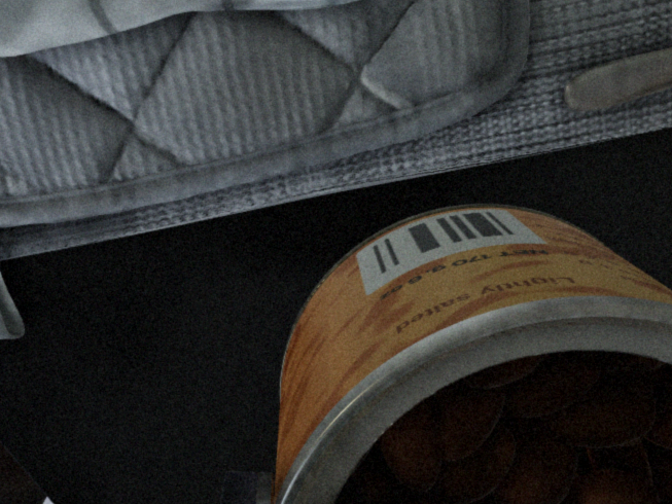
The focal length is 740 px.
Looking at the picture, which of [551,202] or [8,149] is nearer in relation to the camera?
[8,149]

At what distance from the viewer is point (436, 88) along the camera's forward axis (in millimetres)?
243

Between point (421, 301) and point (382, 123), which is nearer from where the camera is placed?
point (421, 301)

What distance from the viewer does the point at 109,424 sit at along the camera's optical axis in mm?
278

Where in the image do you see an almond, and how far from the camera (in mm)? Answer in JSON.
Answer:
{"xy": [602, 490], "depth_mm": 131}

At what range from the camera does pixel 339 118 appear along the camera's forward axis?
24.4 cm

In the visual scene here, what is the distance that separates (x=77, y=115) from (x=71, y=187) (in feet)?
0.081

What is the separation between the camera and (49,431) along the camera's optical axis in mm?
278

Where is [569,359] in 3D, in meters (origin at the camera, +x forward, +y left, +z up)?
(0.125, -0.039, -0.018)

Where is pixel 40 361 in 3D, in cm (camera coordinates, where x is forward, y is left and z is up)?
(27.0, 11.0, -4.1)

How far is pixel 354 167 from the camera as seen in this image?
257mm

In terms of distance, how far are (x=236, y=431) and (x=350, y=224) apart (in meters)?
0.092

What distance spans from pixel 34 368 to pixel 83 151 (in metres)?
0.089

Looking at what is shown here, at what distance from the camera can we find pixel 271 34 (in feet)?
0.761

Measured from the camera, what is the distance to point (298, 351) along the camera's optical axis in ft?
0.459

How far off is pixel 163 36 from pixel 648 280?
169 millimetres

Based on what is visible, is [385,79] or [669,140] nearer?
[385,79]

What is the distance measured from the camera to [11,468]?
0.552 metres
